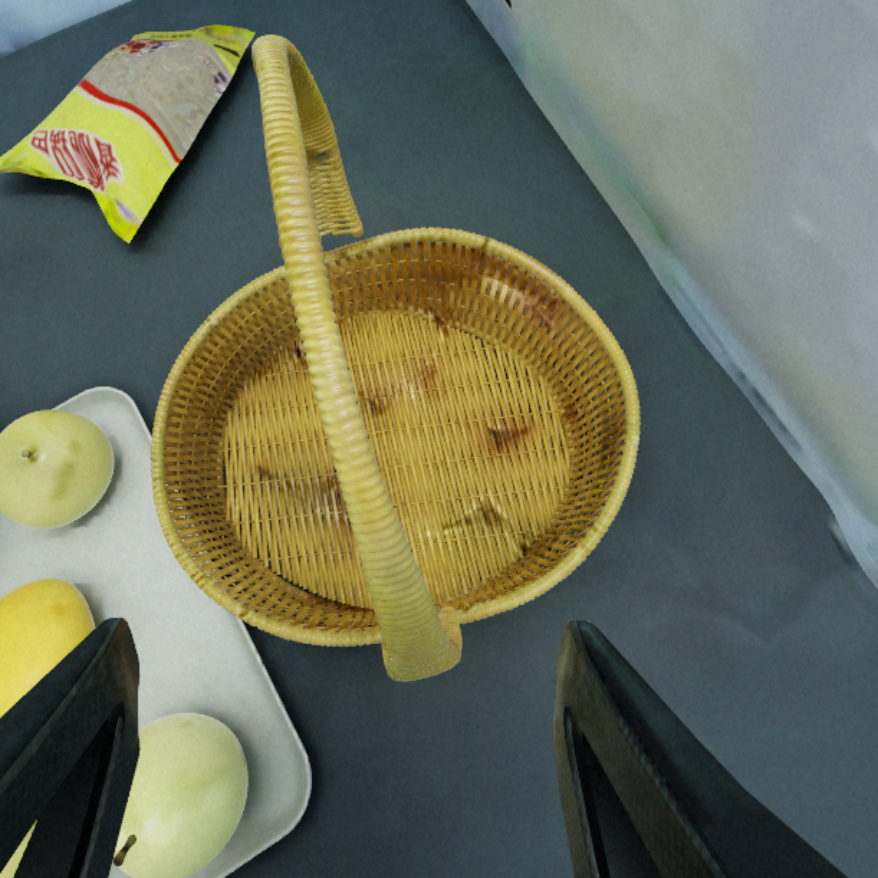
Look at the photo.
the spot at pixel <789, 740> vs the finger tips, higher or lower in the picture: Lower.
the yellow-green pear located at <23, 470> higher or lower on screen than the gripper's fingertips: Higher.
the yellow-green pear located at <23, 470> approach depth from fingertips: 22.0 centimetres.
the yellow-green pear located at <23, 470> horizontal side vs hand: Left.
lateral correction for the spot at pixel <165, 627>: Left.
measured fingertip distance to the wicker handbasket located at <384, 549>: 5.8 centimetres.
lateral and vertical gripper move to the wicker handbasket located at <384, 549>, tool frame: 0.8 centimetres to the right and 2.8 centimetres down.
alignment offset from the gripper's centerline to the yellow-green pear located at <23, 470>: 19.2 centimetres to the left and 13.9 centimetres down.
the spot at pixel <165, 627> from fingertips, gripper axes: 12.2 centimetres to the left, 24.4 centimetres down and 19.7 centimetres forward.
